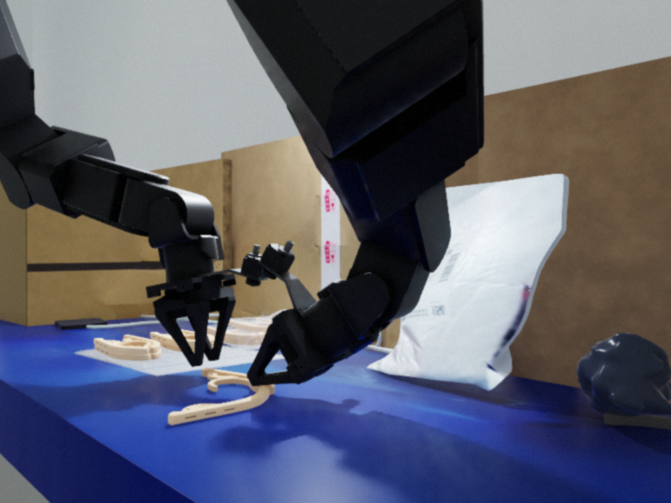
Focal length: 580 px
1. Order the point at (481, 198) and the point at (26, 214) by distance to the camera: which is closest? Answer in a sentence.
The point at (481, 198) is in front.
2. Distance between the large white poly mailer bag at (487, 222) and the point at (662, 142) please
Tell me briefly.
About 197 millimeters.
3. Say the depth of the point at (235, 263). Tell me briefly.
1189 millimeters.
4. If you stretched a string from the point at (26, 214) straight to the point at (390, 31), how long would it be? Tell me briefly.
Around 1055 millimeters, point to point.
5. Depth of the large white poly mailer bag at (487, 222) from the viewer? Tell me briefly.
707 millimeters, roughly.
